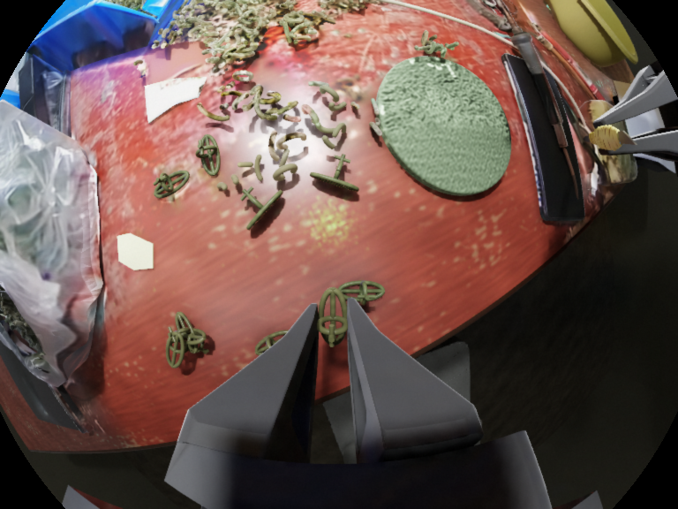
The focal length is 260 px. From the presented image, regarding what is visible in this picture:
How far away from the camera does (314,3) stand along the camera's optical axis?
0.14 metres

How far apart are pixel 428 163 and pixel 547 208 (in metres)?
0.12

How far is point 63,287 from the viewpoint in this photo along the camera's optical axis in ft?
0.30

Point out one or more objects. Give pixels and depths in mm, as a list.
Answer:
- yellow handled knife (604, 133): 55 mm
- blue plastic parts bin (146, 36): 113 mm
- soldering iron (521, 36): 134 mm

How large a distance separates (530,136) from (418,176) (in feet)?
0.41

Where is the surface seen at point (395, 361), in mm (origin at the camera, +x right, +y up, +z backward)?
(13, -26, -57)

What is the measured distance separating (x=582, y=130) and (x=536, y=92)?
0.298 feet

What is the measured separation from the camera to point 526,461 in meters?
0.03

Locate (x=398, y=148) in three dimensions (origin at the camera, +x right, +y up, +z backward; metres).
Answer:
(0.037, 0.066, -0.149)

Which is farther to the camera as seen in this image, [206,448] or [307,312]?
[307,312]

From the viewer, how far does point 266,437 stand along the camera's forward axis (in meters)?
0.04

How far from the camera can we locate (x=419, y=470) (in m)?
0.03

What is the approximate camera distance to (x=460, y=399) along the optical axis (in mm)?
41

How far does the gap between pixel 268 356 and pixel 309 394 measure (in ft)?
0.12

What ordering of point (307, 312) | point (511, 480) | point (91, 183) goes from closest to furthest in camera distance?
1. point (511, 480)
2. point (307, 312)
3. point (91, 183)

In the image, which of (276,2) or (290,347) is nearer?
(290,347)

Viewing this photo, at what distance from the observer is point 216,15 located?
13.3 cm

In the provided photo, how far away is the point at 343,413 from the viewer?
70.1 centimetres
